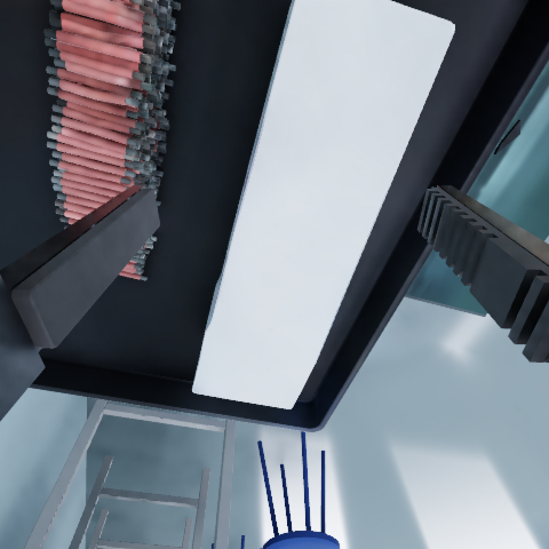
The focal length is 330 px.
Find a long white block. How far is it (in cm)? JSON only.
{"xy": [259, 345], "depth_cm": 20.7}
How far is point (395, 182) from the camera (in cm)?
21.3
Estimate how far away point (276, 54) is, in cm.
17.6
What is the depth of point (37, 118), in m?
0.19
